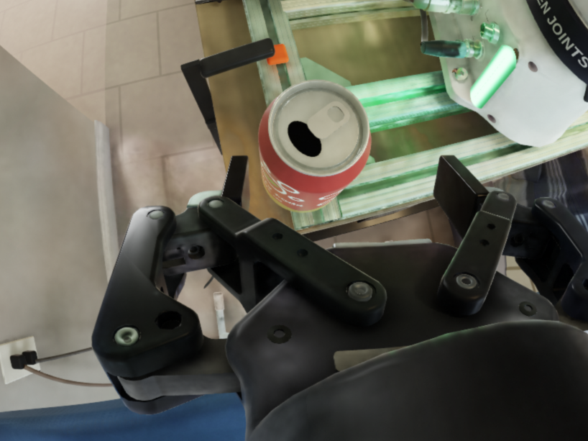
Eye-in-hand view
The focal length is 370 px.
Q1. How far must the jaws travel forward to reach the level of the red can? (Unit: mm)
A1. 20 mm more.

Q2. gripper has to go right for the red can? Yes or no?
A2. No.

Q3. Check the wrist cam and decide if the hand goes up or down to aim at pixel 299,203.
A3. It's down.

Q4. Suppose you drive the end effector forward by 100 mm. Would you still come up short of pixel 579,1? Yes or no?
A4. No.

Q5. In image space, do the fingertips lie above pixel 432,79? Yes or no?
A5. No.

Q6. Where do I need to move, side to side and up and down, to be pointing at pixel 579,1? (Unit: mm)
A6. Move the gripper 164 mm to the right and 96 mm up.

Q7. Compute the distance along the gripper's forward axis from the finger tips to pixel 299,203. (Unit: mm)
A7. About 53 mm.

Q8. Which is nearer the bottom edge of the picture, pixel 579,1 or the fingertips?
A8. The fingertips are nearer the bottom of the picture than pixel 579,1.

